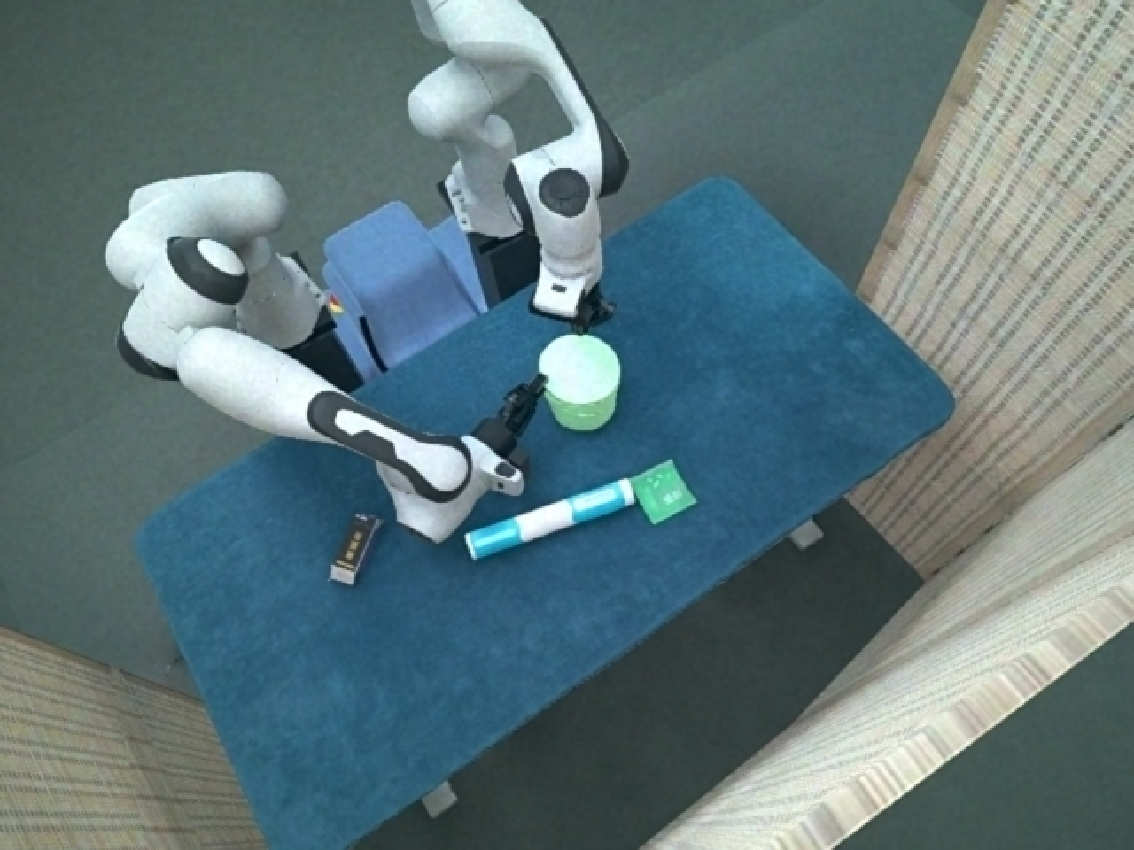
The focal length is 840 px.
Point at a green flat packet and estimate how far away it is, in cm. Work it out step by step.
Position in the image: (656, 491)
Edge pixels: (651, 469), (673, 513)
Apparent span = sqrt((673 - 651)**2 + (513 - 469)**2) = 49 px
Real span ~ 9.0 cm
Distance from the camera = focal length * real span / apparent span = 840 * 9.0 / 49 = 154.3 cm
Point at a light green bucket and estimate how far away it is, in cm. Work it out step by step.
Position in the image: (573, 417)
Edge pixels: (553, 412), (614, 402)
Apparent span = sqrt((614 - 553)**2 + (412 - 402)**2) = 62 px
Real span ~ 11.3 cm
Distance from the camera = focal length * real span / apparent span = 840 * 11.3 / 62 = 153.1 cm
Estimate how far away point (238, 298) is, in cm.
113.9
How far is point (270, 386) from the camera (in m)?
1.12
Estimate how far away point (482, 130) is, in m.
1.50
